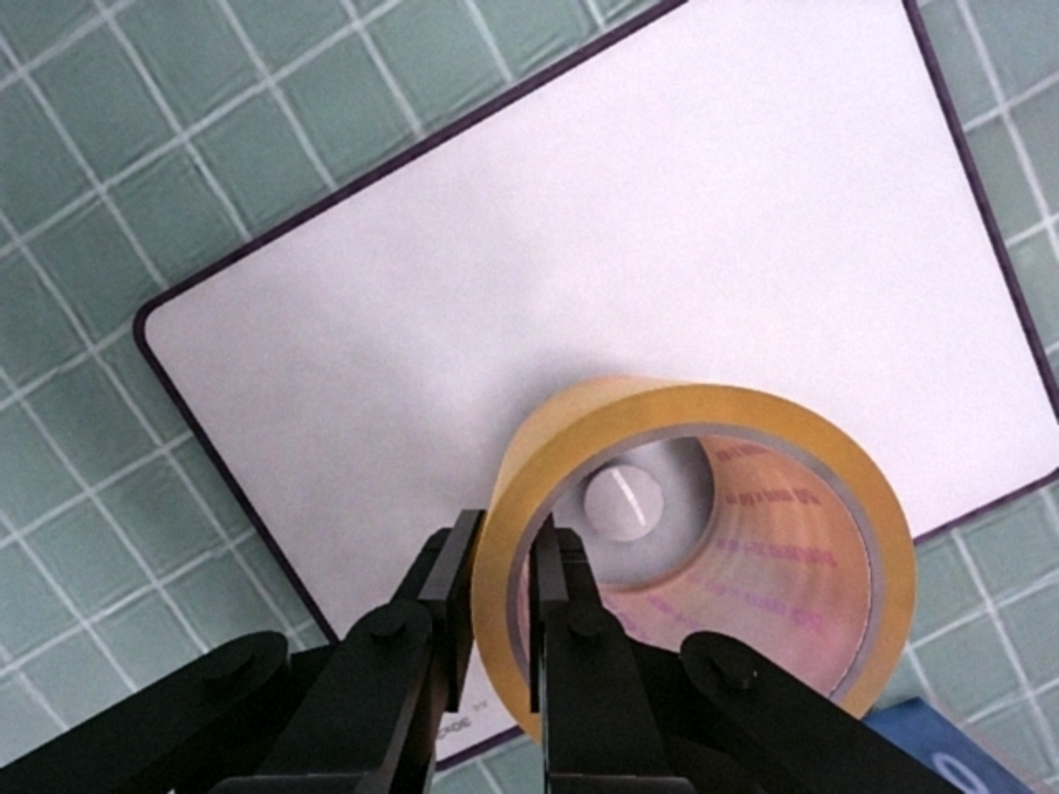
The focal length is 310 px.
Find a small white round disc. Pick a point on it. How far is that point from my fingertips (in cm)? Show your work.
Where the fingertips would meet: at (505, 556), depth ≈ 8.4 cm
Small white round disc: at (621, 500), depth ≈ 11.1 cm
Forward = object depth − fingertip depth = 11.1 − 8.4 = 2.7 cm
Right of the fingertips ≈ 3.9 cm
Down from the fingertips ≈ -0.6 cm
Straight-line distance = √(forward² + right² + down²) = √(2.7² + 3.9² + (-0.6)²) = 4.8 cm
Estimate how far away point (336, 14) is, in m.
0.11
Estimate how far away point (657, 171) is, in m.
0.11
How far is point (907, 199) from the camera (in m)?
0.11
